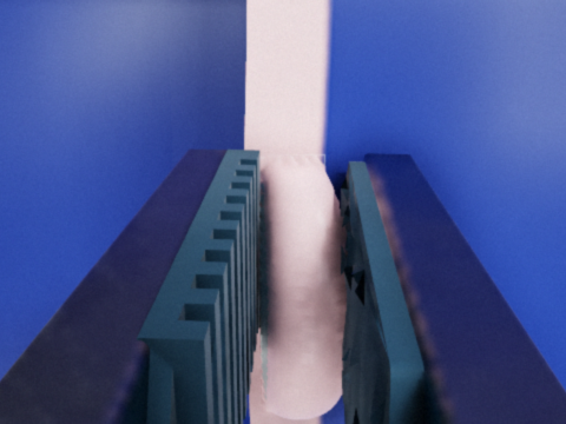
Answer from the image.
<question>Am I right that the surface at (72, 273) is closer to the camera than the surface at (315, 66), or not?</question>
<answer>No.</answer>
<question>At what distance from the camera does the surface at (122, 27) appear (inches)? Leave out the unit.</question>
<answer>8.5</answer>
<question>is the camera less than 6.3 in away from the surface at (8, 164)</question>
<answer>No.</answer>
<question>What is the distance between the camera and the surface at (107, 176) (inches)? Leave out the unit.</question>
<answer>8.7</answer>
